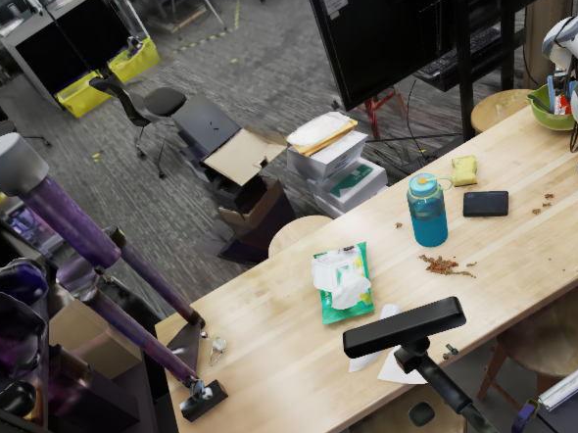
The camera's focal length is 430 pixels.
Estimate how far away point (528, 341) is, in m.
1.295
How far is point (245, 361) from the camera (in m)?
1.188
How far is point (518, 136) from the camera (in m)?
1.387
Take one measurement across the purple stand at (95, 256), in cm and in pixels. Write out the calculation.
Actual size ≈ 18.3 cm
Edge pixels: (65, 289), (120, 231)
Size in the image = √((120 − 65)² + (289 − 231)²) = 80 px
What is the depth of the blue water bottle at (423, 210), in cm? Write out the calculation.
Actual size ≈ 9.6 cm
Edge pixels: (409, 209), (445, 212)
Size in the image = √((445 − 409)² + (212 − 209)²) = 36 px
Distance from the camera = focal length × actual size / size in the image = 430 × 9.6 / 36 = 114.7 cm
